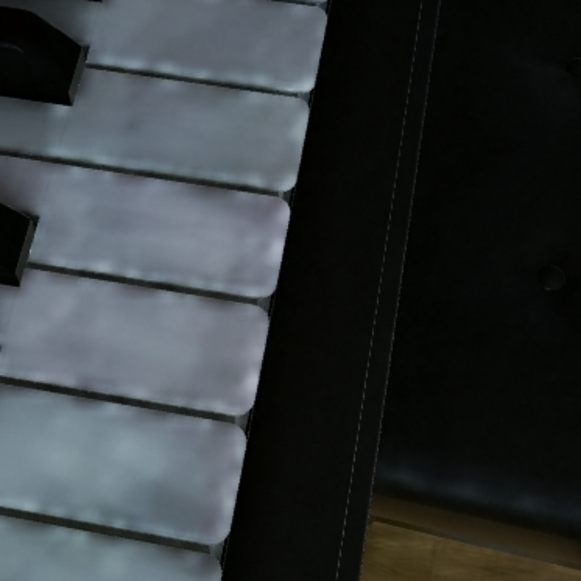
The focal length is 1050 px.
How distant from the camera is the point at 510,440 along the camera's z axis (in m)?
0.479

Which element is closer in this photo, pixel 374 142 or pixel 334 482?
pixel 334 482

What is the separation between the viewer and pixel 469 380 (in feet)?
1.605

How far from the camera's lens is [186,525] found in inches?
6.83

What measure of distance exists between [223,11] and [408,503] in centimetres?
31.5

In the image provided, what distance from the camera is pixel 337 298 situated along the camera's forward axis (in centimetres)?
21.5

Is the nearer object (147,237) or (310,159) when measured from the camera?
(147,237)

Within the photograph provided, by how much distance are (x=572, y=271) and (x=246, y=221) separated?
35.9cm

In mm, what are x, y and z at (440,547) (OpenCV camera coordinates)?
(135, 232, 943)

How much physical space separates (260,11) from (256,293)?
6.6 centimetres

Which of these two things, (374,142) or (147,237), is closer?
(147,237)

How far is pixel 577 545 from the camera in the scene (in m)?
0.489

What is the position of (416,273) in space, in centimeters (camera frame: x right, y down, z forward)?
(6.1, -0.8, 51.3)

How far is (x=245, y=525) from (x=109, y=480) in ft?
0.097

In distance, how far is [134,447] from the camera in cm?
17.9

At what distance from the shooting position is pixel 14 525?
0.172m

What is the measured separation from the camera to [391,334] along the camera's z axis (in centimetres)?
21.6

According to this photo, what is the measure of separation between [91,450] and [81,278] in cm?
3.4

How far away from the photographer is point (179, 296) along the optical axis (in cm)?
19.3

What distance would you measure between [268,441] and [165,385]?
1.04 inches

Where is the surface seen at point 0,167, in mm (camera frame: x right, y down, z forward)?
(-57, -24, 204)
